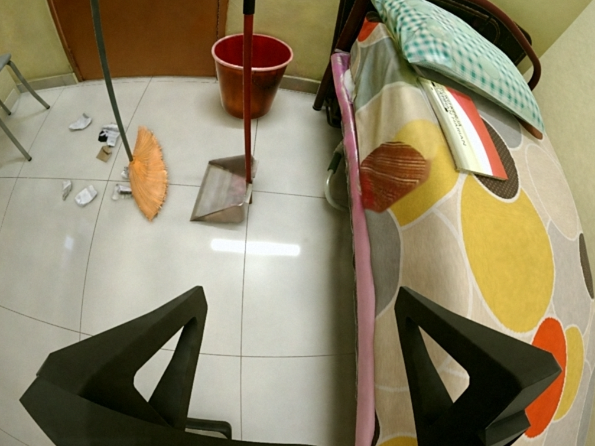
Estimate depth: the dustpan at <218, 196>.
The depth is 0.953 metres.
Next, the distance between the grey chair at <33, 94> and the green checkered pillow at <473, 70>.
It comes to 1.851 metres.
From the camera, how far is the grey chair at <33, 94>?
Estimated at 0.759 metres.
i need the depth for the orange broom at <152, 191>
Its depth is about 0.891 metres.
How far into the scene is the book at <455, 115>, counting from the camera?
0.505 metres.
